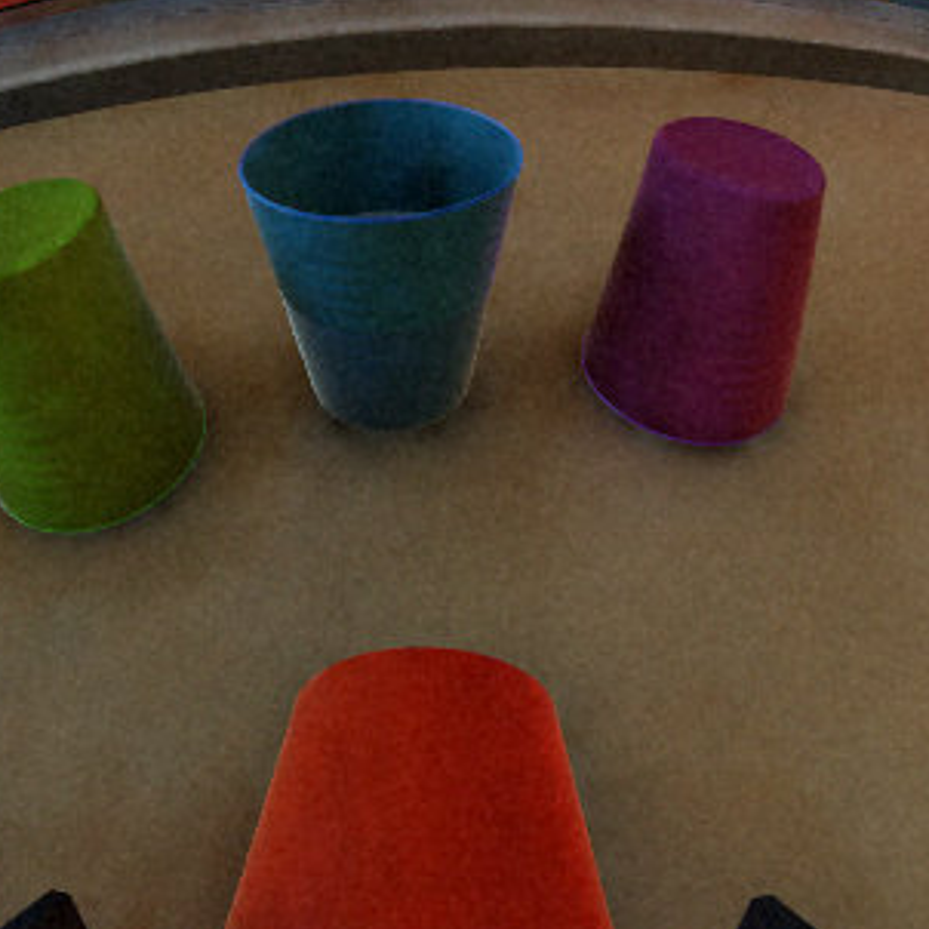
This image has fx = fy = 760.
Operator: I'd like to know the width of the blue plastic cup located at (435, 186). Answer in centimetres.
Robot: around 6.4 cm
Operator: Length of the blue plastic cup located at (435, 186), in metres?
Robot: around 0.098 m
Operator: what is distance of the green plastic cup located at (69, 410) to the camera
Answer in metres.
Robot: around 0.184 m
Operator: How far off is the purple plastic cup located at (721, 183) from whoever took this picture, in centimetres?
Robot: around 18.0 cm
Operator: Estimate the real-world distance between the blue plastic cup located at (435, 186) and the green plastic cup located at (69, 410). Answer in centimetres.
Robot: around 13.0 cm
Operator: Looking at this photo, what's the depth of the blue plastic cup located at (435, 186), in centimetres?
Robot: around 23.3 cm
